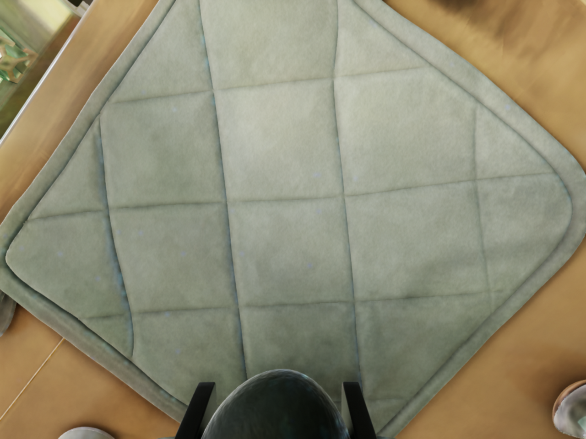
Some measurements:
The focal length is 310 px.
<question>Estimate the distance from the camera to the surface at <316, 8>. In cm, please. Tell me briefly.</question>
<answer>The surface at <316, 8> sits about 12.9 centimeters away.</answer>
<question>How far off is the surface at <137, 93> from whoever took this picture, in cm? Tell me briefly.</question>
<answer>I'd estimate 13.7 centimeters.</answer>
<question>Depth to the surface at <90, 233>, please. In cm, please. Tell me briefly.</question>
<answer>About 14.4 centimeters from the camera.</answer>
<question>For this image, determine the depth of the surface at <301, 356>. In cm, please. Tell me briefly.</question>
<answer>14.9 centimeters, roughly.</answer>
<question>Looking at this photo, would you say the surface at <56, 342> is nearer to the camera than the surface at <229, 72>? True or false?</question>
<answer>false</answer>
<question>Give me the range from the camera to the surface at <404, 268>. In cm, please. Tell me briefly.</question>
<answer>About 14.2 centimeters from the camera.</answer>
<question>The surface at <316, 8> is how far from the surface at <404, 268>, in cm? Tell me briefly.</question>
<answer>Just about 11.8 centimeters.</answer>
